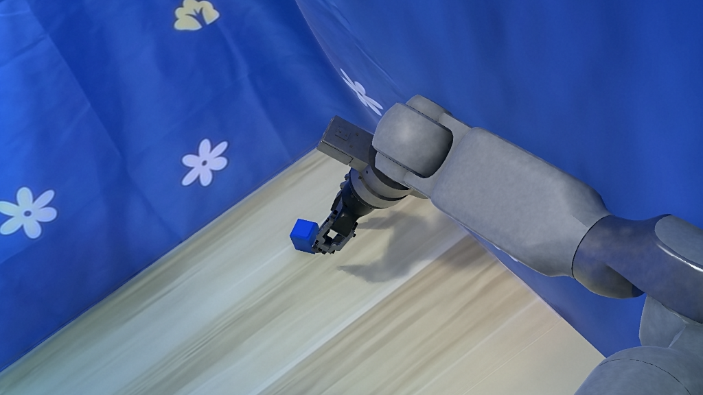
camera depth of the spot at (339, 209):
117 cm.
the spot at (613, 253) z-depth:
80 cm.
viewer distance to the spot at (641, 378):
64 cm.
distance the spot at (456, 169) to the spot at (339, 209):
27 cm.
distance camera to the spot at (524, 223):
87 cm.
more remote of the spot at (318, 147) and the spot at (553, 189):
The spot at (318, 147).
